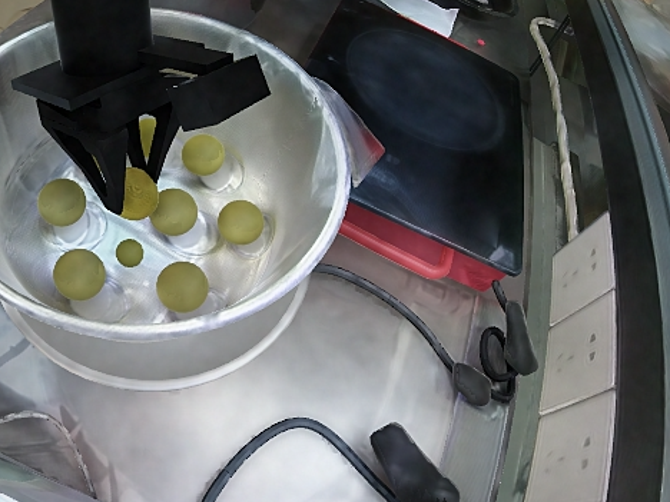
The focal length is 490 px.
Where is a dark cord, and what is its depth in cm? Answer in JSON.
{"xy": [216, 486], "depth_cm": 30.6}
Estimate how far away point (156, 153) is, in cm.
31.8
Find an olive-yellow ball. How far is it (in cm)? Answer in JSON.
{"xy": [239, 213], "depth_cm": 34.4}
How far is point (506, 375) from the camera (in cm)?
39.0
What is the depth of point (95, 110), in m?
0.25
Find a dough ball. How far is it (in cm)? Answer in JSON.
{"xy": [142, 185], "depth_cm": 32.3}
